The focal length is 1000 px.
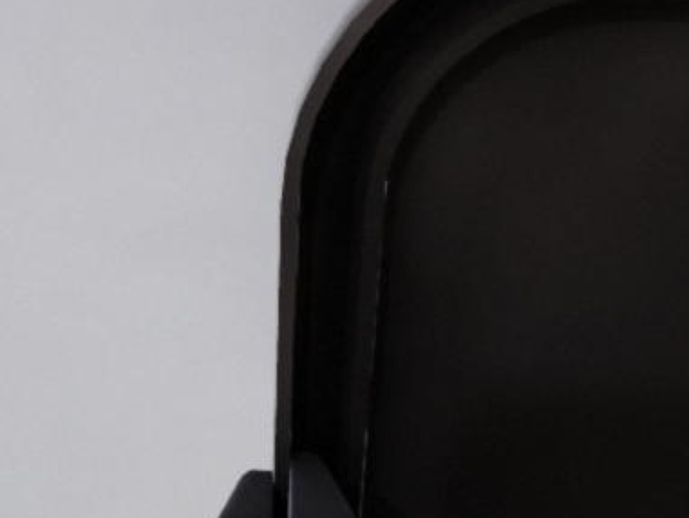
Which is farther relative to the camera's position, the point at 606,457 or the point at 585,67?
the point at 606,457

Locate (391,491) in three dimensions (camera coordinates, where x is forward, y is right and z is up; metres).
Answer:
(0.111, 0.005, -0.025)

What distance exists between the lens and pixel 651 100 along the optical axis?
90 millimetres

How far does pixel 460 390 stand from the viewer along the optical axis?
0.344ft

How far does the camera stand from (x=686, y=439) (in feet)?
0.36

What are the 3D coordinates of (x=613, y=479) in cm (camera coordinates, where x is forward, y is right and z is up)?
(11.3, 3.0, -2.4)

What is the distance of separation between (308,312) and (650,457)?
0.04m

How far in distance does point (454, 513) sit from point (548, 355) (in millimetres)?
23

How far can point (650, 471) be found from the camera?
11.3 cm

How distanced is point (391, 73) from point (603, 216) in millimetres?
26

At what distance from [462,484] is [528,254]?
2.9cm

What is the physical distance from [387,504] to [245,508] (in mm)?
21

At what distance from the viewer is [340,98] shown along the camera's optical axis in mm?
87

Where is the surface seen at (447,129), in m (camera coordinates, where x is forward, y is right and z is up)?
(0.090, 0.009, 0.012)

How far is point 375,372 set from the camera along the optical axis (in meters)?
0.10

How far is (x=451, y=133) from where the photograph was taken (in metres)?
0.09

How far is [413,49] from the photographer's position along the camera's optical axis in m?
0.09

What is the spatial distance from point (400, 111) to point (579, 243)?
0.081ft

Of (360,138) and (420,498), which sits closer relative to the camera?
(360,138)

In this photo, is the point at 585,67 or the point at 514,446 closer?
the point at 585,67

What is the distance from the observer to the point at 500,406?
4.20 inches
